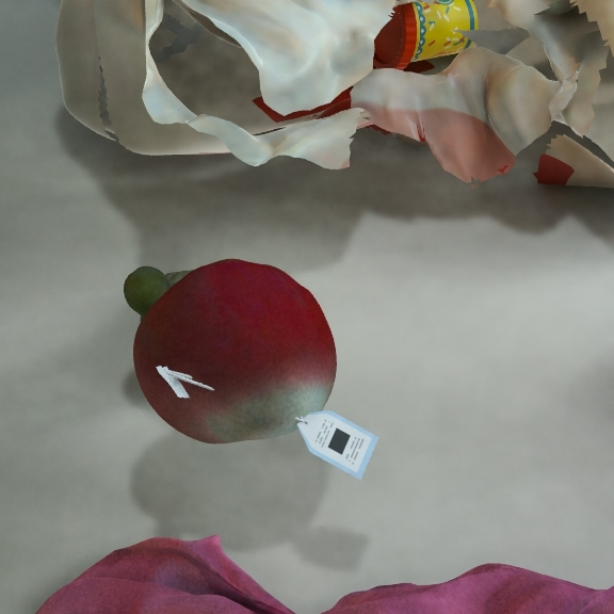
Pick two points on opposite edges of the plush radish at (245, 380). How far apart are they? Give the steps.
Real size ≈ 7.7 cm
Opposite edges: (231, 442), (273, 266)
Size in pixels = √((273 - 231)² + (442 - 266)²) = 181 px
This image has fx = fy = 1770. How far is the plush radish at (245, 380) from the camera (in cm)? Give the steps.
Distance = focal length · real size / size in pixels = 1770 · 7.7 / 181 = 75.3 cm
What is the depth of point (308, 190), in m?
0.960
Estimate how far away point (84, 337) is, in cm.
85.8
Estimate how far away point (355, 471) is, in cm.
71.6
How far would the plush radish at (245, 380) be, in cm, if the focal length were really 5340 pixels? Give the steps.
Distance = focal length · real size / size in pixels = 5340 · 7.7 / 181 = 227.2 cm
